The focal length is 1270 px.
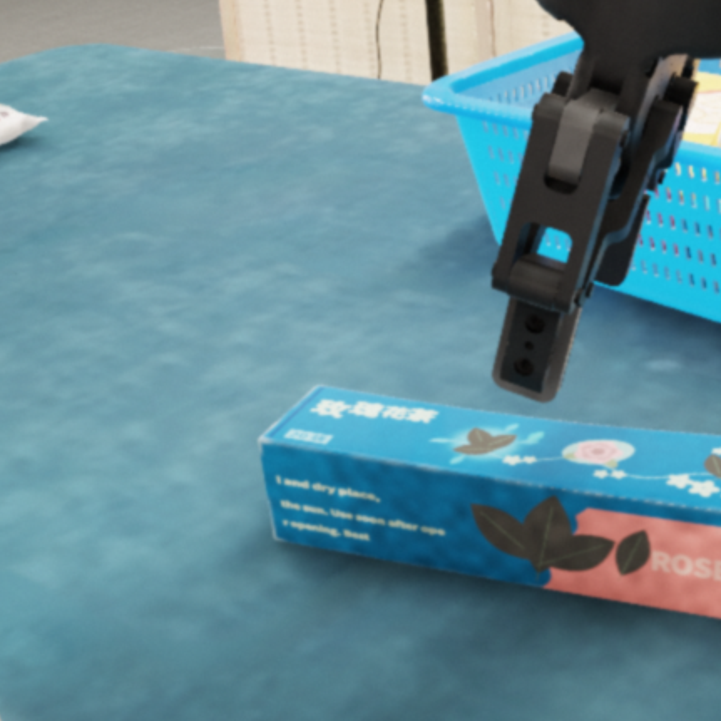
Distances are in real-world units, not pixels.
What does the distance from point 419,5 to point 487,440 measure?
1424mm

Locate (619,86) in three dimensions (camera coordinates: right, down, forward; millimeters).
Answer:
(74, -79, 363)

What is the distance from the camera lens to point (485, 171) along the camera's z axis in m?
0.722

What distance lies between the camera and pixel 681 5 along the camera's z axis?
34.8cm

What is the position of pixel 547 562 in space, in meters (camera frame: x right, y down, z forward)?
(0.070, 0.075, 0.470)

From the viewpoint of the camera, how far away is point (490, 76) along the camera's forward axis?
74.6cm

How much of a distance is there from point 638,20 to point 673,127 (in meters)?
0.042

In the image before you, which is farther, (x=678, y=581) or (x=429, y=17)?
(x=429, y=17)

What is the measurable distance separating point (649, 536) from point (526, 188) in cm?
15.6

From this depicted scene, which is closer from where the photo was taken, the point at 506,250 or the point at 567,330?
the point at 506,250

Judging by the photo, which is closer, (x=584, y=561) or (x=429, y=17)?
(x=584, y=561)

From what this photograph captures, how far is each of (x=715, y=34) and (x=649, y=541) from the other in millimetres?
182

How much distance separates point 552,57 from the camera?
77.8 centimetres

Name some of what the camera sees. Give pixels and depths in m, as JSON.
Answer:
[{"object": "long blue box", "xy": [504, 517], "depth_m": 0.470}]

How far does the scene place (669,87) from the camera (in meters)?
0.402

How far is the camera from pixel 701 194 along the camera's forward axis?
0.608 meters

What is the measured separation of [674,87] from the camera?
1.321 ft

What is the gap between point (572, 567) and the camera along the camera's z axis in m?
0.467
